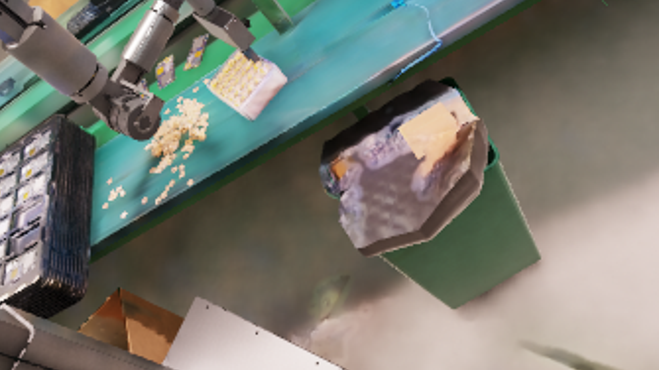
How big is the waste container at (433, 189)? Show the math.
Real size ≈ 35.7 cm
Edge pixels: (339, 214), (483, 122)
Apparent size = √((483 - 339)² + (214 - 122)²) = 171 px
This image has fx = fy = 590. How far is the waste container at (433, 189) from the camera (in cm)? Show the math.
Distance from the camera = focal length × real size / apparent size = 590 × 35.7 / 171 = 123.2 cm
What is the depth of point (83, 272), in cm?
154.8
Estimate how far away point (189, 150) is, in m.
1.563
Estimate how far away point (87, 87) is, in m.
1.089
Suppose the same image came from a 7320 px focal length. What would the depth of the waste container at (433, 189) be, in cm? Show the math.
Distance from the camera = focal length × real size / apparent size = 7320 × 35.7 / 171 = 1528.2 cm
